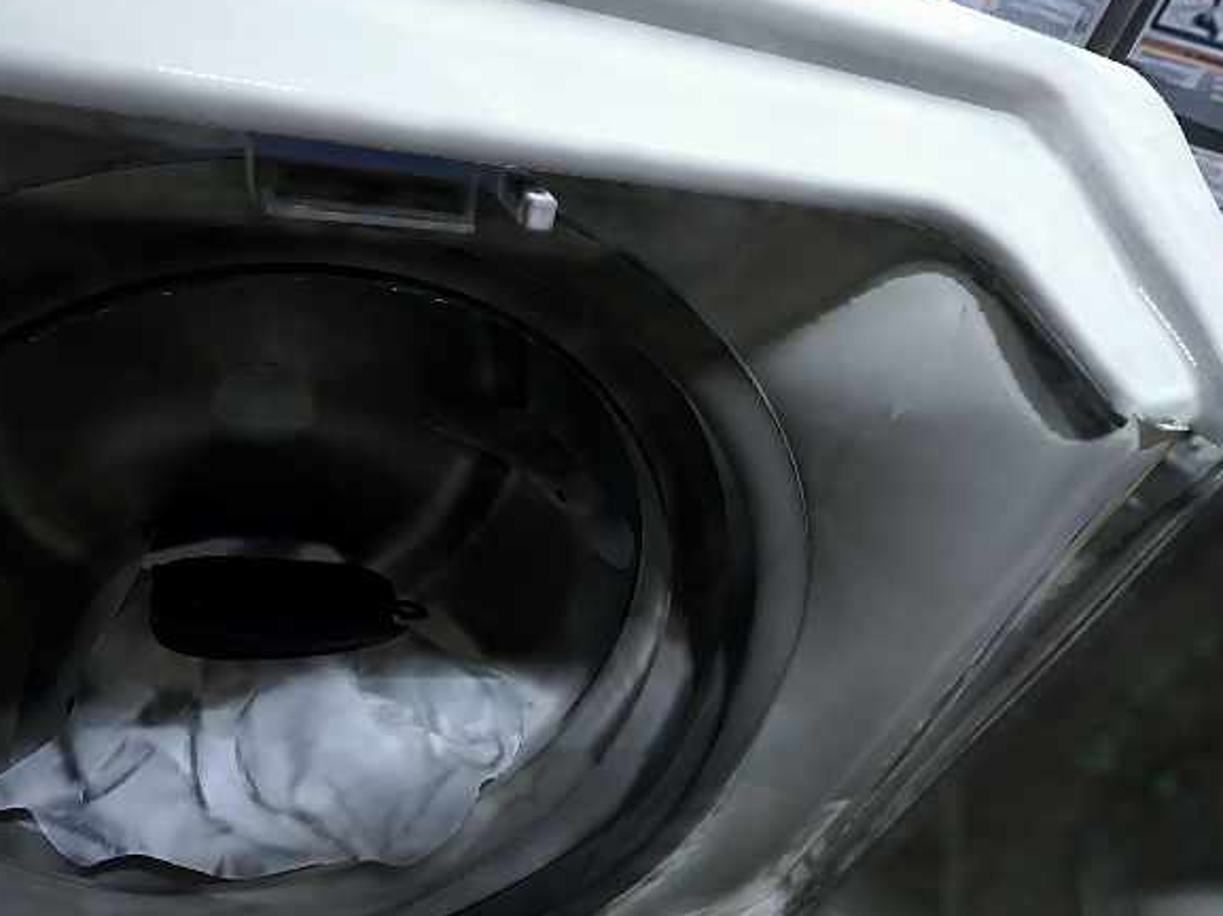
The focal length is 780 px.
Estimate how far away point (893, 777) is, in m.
0.43
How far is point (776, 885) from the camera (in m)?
0.52
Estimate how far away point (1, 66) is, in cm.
15.3
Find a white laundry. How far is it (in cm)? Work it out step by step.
Location: (335, 770)
Endpoints: (65, 724), (506, 766)
Span in the image = √((506 − 65)² + (766 − 724)²) = 443 px
Physical span ≈ 27.8 cm
Depth = focal length × physical span / span in the image = 780 × 27.8 / 443 = 48.9 cm
